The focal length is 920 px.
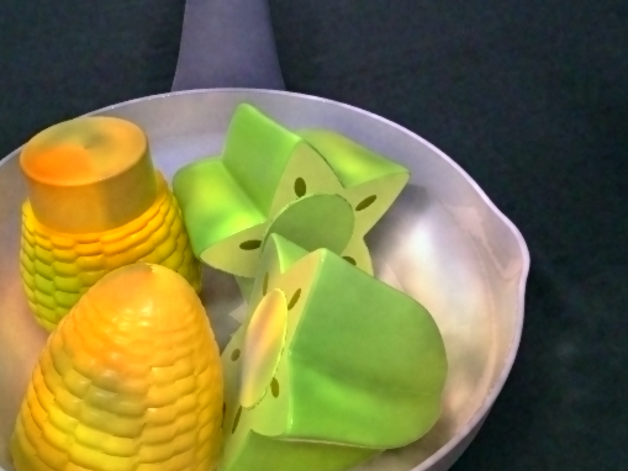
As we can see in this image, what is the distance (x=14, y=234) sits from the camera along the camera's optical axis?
0.693 ft

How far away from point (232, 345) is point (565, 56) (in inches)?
6.56

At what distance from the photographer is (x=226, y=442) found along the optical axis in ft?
0.577

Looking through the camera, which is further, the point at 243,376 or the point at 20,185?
the point at 20,185

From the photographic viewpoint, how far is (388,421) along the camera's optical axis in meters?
0.164

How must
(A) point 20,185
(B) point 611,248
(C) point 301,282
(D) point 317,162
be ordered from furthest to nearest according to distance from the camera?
(B) point 611,248
(A) point 20,185
(D) point 317,162
(C) point 301,282

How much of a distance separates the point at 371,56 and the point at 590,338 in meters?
0.123

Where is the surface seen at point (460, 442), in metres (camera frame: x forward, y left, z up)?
(0.158, -0.025, -0.036)

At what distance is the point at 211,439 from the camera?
172mm

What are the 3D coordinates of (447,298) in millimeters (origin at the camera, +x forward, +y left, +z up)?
(209, -30, -15)

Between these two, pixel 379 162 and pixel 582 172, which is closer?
pixel 379 162

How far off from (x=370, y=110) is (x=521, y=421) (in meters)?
0.112

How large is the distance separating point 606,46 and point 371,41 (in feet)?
0.257

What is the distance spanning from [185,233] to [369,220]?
0.133ft

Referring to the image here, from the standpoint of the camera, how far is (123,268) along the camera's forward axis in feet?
0.542

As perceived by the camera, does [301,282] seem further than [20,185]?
No

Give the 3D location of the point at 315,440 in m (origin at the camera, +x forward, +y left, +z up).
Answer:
(0.154, 0.000, -0.034)

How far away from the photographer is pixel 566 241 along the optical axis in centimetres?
23.8

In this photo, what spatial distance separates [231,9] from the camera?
246 mm

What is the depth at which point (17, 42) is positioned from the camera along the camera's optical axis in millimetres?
293

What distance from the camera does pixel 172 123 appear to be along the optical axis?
0.229 m

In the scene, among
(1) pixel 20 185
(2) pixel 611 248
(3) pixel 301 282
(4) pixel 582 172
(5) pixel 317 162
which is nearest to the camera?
(3) pixel 301 282

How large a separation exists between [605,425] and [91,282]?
112 mm
